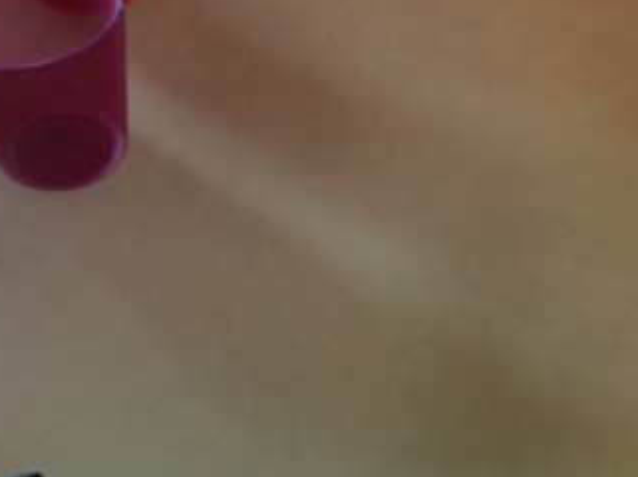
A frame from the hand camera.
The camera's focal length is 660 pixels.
- What's the distance to the spot at pixel [442, 372] from the camera position?
1: 54.3 centimeters 2: 27.2 centimeters 3: 13.6 centimeters 4: 108.4 centimeters
- 2
- Tell me how far into the scene the spot at pixel [267, 458] sits, measured from the camera.
1: 11.4 centimeters 2: 24.7 centimeters
- 2
- Tell me how far into the scene the spot at pixel [511, 352] sits, measured from the camera.
1: 16.8 centimeters 2: 10.1 centimeters 3: 46.3 centimeters 4: 27.9 centimeters
- 4
- Who's farther from the camera here, the spot at pixel [619, 374] or the spot at pixel [249, 0]?
1: the spot at pixel [249, 0] 2: the spot at pixel [619, 374]
- 1
- Distance of the spot at pixel [241, 163] from camera < 13 centimeters?
1: No 2: Yes
- 1
- Say how far the spot at pixel [267, 458] is from the spot at pixel [255, 279].
1: 7.7 centimeters 2: 14.2 centimeters
- 1
- What distance is the spot at pixel [255, 279] from the camera at?
1: 17.0 centimeters 2: 28.9 centimeters
- 2
